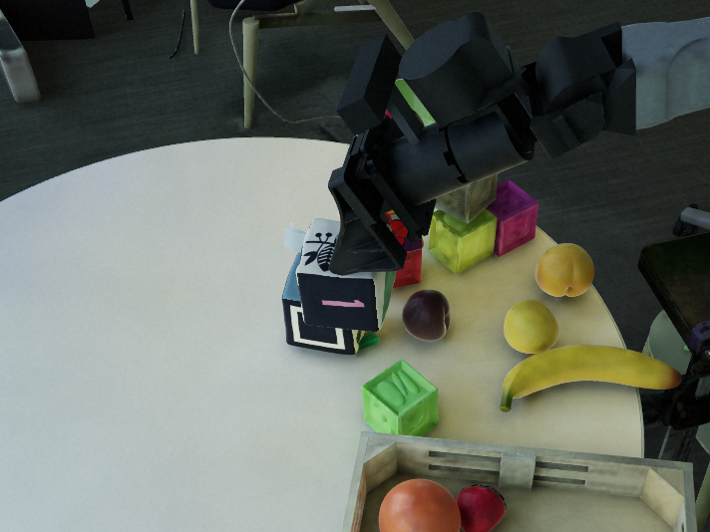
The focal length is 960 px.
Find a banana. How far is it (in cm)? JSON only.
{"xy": [532, 376], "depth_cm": 96.7}
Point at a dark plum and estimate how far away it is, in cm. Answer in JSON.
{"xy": [425, 316], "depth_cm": 101.4}
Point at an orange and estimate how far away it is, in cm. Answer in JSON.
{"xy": [408, 510], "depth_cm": 82.5}
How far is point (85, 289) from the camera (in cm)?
114.5
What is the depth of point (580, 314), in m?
1.059
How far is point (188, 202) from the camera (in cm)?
123.6
